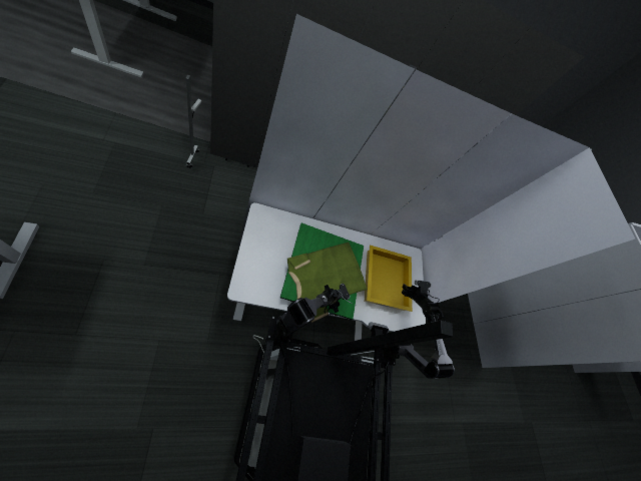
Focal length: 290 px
how far apart the board at (305,239) and the spot at (283,431)
Answer: approx. 95cm
Please tell me the depth of the spot at (310,15) as seen from the camera.
Answer: approx. 158cm
Guess how far the open container at (384,288) is from the lens.
Answer: approx. 182cm
Does the gap between the lens and the spot at (391,461) exceed 130cm?
Answer: yes
Measure the straight-line distance from the spot at (228,72) to the open container at (384,288).
Answer: approx. 172cm
does the board at (305,239) exceed 100cm in distance from the camera
Answer: yes
